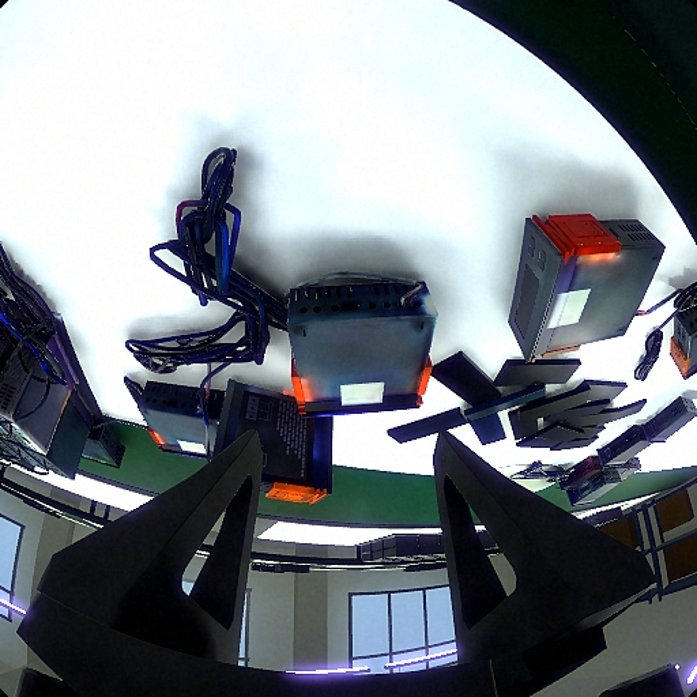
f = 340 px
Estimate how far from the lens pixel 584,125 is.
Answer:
100 millimeters
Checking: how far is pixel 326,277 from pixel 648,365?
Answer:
296 millimeters
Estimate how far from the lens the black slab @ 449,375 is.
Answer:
233 millimeters
